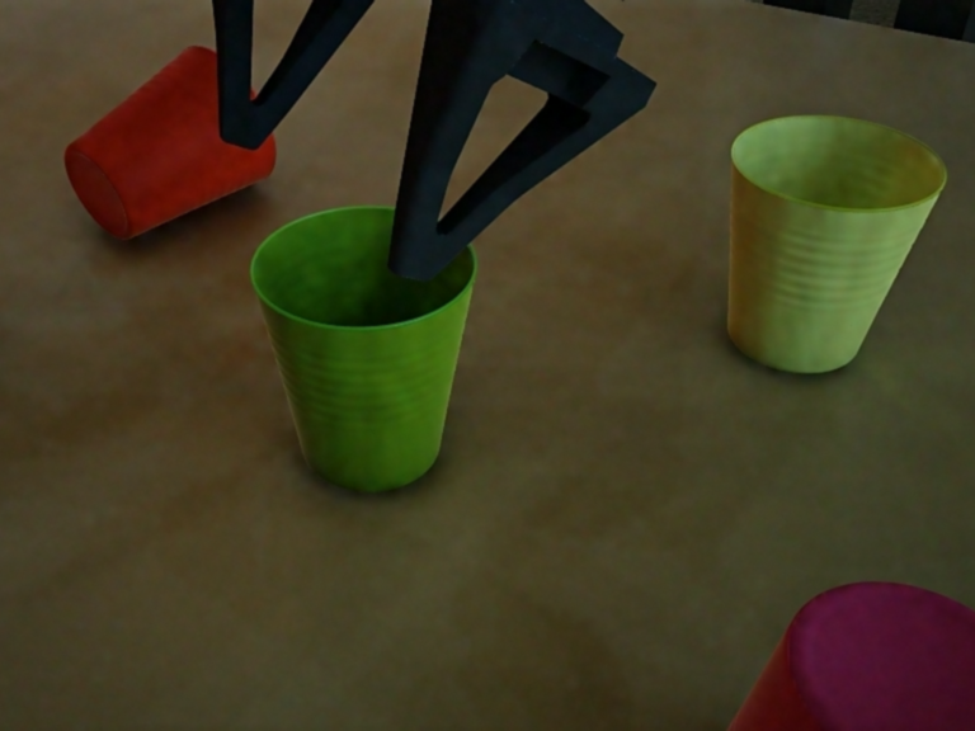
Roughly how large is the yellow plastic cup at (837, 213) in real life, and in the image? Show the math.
Real size ~ 10.2 cm
Edges: (834, 369), (840, 116)
Size in the image = sqrt((840 - 834)**2 + (369 - 116)**2) = 253 px
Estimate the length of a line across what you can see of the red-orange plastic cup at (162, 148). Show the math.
Real size ~ 6.2 cm
Edges: (127, 97), (203, 205)
Size in the image = sqrt((203 - 127)**2 + (205 - 97)**2) = 132 px
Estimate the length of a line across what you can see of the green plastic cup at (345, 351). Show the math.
Real size ~ 10.1 cm
Edges: (319, 477), (376, 205)
Size in the image = sqrt((376 - 319)**2 + (477 - 205)**2) = 278 px
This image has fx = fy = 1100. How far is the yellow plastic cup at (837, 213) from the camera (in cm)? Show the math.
Distance = focal length * real size / size in the image = 1100 * 10.2 / 253 = 44.3 cm
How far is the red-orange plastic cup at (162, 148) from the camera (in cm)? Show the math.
Distance = focal length * real size / size in the image = 1100 * 6.2 / 132 = 51.7 cm
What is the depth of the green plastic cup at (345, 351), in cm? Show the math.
Distance = focal length * real size / size in the image = 1100 * 10.1 / 278 = 40.0 cm
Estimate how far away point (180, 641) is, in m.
0.351
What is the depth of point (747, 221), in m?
0.417
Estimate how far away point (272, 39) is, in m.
0.747
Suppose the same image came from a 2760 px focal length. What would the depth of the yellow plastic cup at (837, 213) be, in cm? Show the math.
Distance = focal length * real size / size in the image = 2760 * 10.2 / 253 = 111.3 cm
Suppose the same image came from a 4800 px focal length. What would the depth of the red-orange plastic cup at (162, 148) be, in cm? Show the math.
Distance = focal length * real size / size in the image = 4800 * 6.2 / 132 = 225.5 cm
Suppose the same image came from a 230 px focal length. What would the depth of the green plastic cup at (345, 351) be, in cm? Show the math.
Distance = focal length * real size / size in the image = 230 * 10.1 / 278 = 8.4 cm
